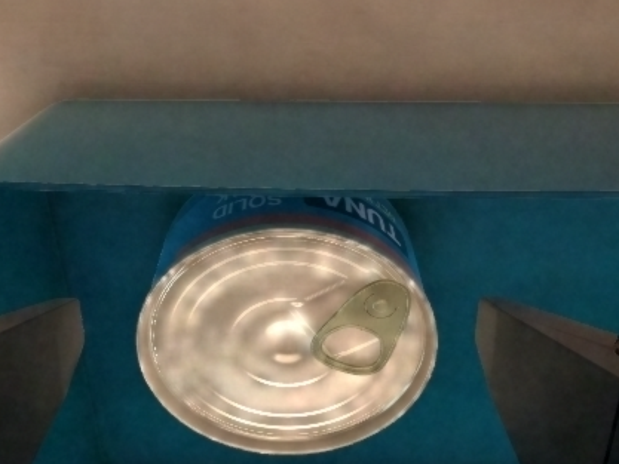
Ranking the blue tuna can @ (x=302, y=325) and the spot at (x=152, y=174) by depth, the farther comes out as the blue tuna can @ (x=302, y=325).
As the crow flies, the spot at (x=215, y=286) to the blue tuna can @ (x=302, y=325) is 2.8 cm.
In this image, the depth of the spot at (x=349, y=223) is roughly 18.6 cm.
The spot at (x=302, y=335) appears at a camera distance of 20.2 cm.
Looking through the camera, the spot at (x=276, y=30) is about 19.5 cm away.
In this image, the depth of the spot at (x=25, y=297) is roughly 21.0 cm.
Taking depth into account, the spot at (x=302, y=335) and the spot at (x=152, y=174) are 7.4 cm apart.
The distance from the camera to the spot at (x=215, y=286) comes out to 19.0 cm.
